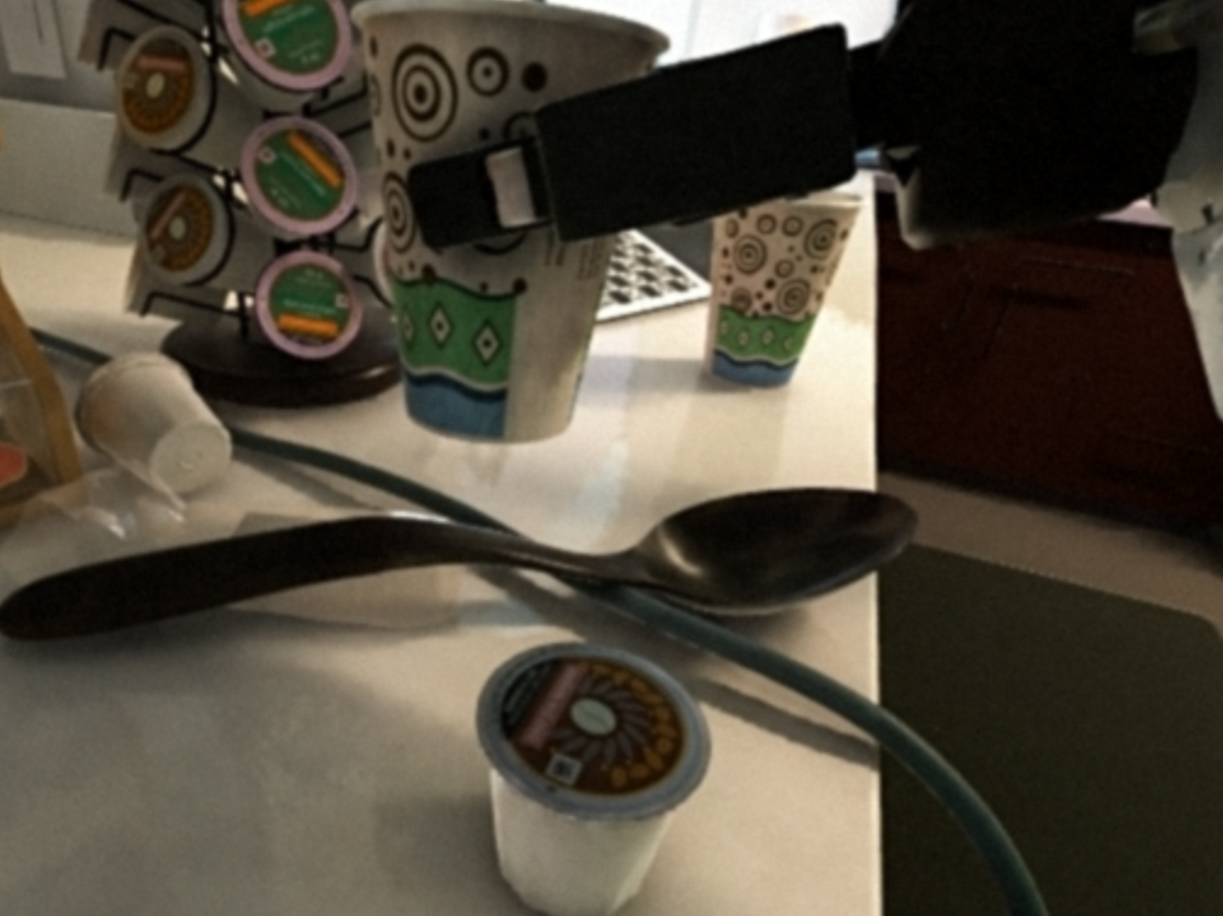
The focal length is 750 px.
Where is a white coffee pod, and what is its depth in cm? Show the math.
Pixel: (566, 839)
Opposite edges: (578, 643), (623, 903)
Apparent span = sqrt((623 - 578)^2 + (903 - 643)^2) = 264 px
Physical span ≈ 5.7 cm
Distance = focal length * physical span / apparent span = 750 * 5.7 / 264 = 16.2 cm
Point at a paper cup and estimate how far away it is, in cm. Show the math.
Pixel: (795, 259)
Opposite edges: (711, 254), (822, 302)
Apparent span = sqrt((822 - 711)^2 + (302 - 254)^2) = 121 px
Physical span ≈ 7.3 cm
Distance = focal length * physical span / apparent span = 750 * 7.3 / 121 = 45.2 cm
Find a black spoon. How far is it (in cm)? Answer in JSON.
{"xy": [749, 576], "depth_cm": 28.5}
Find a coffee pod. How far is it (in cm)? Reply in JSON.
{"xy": [144, 427], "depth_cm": 28.9}
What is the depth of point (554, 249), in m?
0.20
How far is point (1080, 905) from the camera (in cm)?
112.4
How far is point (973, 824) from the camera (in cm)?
20.8
